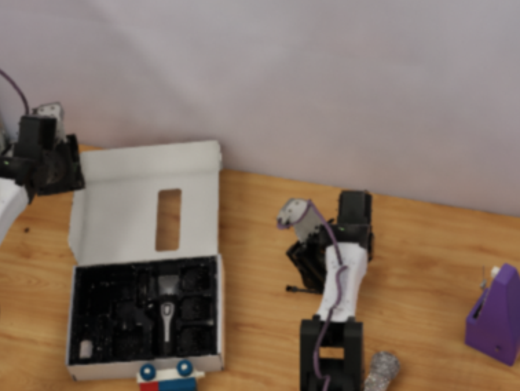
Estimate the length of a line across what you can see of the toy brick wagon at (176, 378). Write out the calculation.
Actual span ≈ 11.6 cm
Edges: (137, 383), (204, 376)
Apparent span = √((204 − 137)² + (383 − 376)²) = 67 px
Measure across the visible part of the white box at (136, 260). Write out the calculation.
Actual span ≈ 27.4 cm
Edges: (76, 260), (222, 260)
Apparent span = 222 − 76 = 146 px
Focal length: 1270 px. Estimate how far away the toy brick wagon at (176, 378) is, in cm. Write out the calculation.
Distance = focal length × actual span / apparent span = 1270 × 11.6 / 67 = 219.9 cm
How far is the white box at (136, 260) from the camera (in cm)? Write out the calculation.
Distance = focal length × actual span / apparent span = 1270 × 27.4 / 146 = 238.3 cm
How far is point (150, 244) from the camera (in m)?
2.355
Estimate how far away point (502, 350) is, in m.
2.175
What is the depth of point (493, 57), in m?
2.067
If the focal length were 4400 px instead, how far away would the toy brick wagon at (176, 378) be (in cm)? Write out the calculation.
Distance = focal length × actual span / apparent span = 4400 × 11.6 / 67 = 761.8 cm
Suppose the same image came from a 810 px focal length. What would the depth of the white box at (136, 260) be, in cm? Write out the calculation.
Distance = focal length × actual span / apparent span = 810 × 27.4 / 146 = 152.0 cm
